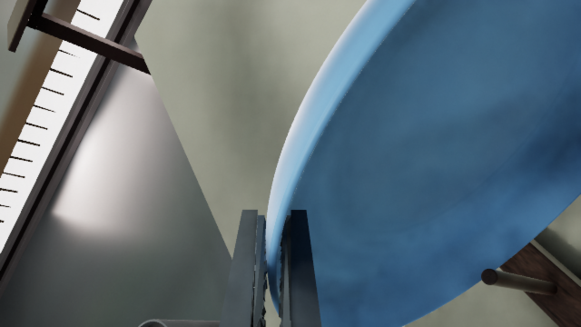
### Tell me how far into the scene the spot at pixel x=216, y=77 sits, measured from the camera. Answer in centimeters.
~63.7 cm

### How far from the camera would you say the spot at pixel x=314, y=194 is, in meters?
~0.150 m

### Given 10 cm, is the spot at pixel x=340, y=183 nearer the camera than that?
No

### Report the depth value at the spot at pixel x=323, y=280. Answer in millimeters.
~181 mm

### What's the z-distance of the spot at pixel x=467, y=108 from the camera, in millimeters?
~168 mm

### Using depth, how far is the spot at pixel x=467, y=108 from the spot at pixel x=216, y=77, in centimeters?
~50.6 cm

